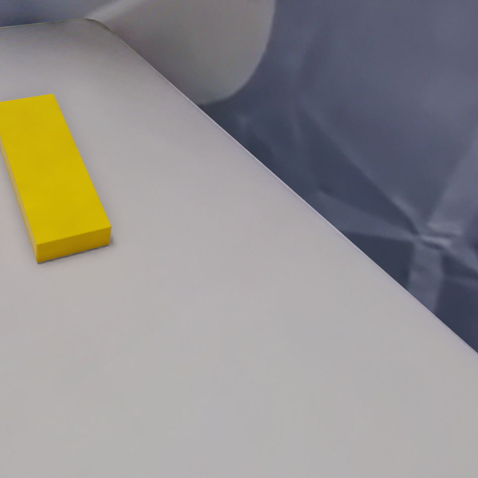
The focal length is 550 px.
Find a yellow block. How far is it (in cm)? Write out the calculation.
Pixel: (31, 157)
Endpoints: (12, 186), (83, 162)
Size in the image = √((83 - 12)² + (186 - 162)²) = 75 px
True size ≈ 3.2 cm
Depth = focal length · true size / size in the image = 550 · 3.2 / 75 = 23.5 cm
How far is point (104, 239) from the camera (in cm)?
23.4
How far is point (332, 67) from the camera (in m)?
0.34
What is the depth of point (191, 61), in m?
0.41
